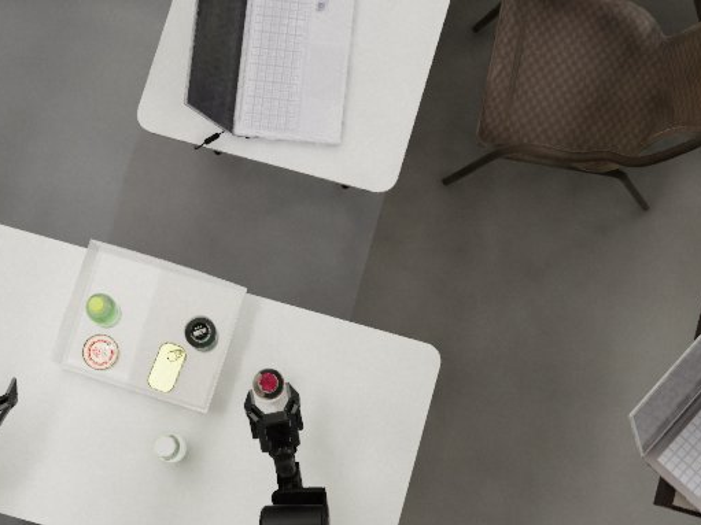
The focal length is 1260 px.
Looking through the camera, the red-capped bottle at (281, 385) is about 8.3 feet away.
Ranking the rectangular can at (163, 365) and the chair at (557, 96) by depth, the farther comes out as the chair.
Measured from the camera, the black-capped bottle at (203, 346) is 8.3 feet away.
